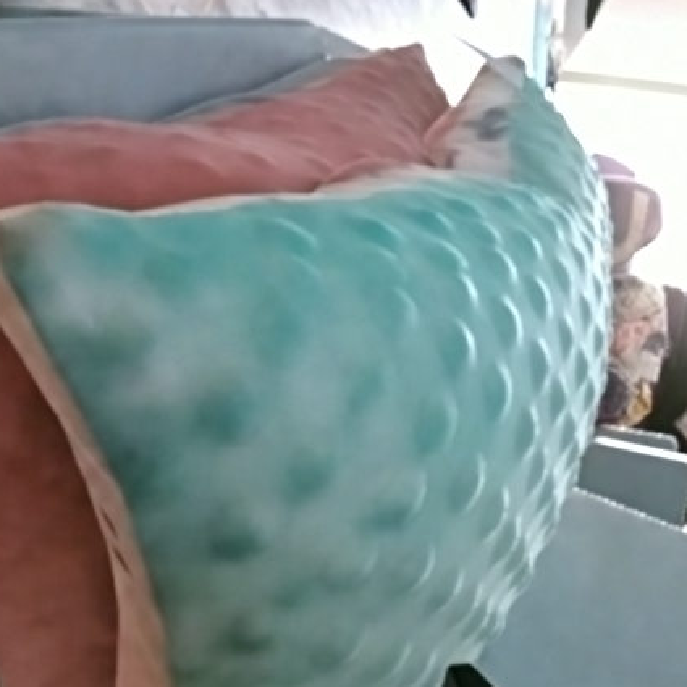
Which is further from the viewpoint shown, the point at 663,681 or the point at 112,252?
the point at 663,681

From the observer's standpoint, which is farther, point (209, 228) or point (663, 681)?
point (663, 681)

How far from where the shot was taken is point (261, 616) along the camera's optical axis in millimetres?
142

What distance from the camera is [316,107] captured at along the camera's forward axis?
1.045 feet

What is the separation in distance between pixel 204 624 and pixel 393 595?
4.2 cm

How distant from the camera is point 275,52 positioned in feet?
1.265

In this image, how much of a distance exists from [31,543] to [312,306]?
10.5cm

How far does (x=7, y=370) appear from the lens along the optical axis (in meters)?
0.162

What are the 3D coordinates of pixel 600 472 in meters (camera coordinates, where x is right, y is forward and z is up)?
(0.422, 1.170, -0.218)

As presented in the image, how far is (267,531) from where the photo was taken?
0.135 meters

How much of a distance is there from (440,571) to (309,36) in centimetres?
34.4

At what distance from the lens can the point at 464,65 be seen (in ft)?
5.770

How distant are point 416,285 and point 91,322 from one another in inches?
2.92

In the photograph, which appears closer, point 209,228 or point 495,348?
point 209,228

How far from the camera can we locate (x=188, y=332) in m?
0.125

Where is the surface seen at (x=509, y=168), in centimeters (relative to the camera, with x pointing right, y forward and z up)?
(7.6, 32.4, 7.7)

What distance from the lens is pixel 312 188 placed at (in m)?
0.229

